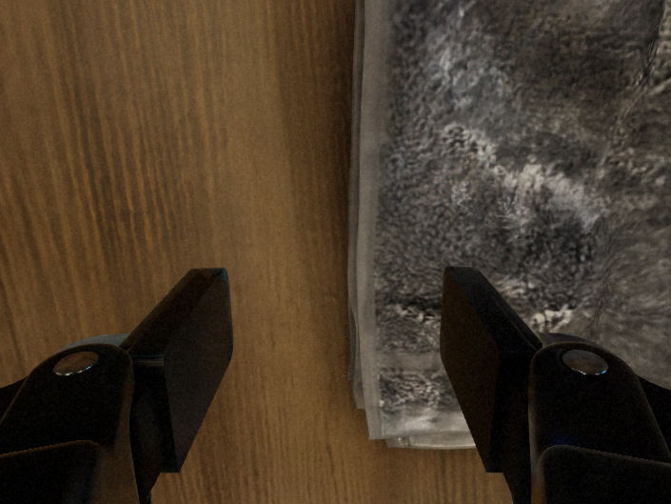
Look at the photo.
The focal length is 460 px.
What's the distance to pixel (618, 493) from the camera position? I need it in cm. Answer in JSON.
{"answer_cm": 3}
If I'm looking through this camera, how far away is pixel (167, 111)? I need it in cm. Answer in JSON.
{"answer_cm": 16}
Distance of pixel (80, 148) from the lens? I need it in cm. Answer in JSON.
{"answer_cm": 17}
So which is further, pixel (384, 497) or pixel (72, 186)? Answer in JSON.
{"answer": "pixel (384, 497)"}
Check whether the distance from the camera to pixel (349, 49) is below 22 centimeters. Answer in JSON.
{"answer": true}
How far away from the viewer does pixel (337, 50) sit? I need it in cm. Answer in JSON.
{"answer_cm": 16}
